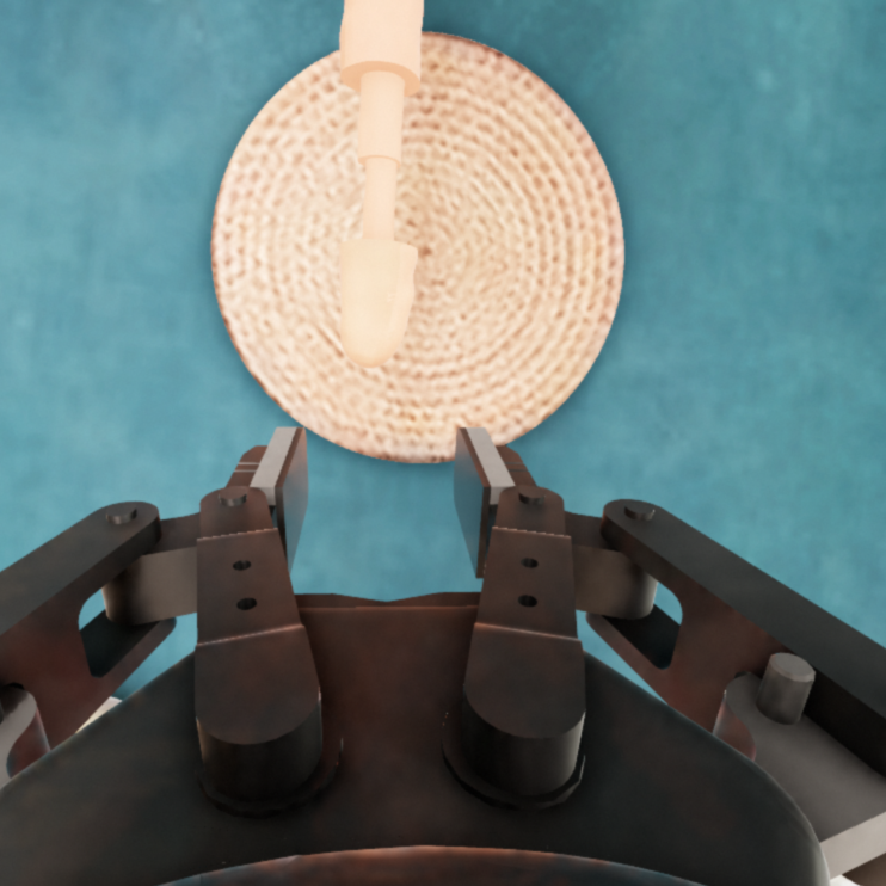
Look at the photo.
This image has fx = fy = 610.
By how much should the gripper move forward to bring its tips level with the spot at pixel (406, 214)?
11 cm forward.
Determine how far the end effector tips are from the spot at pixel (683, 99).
21 cm from the fingertips.
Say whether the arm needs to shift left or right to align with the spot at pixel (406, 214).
Right!
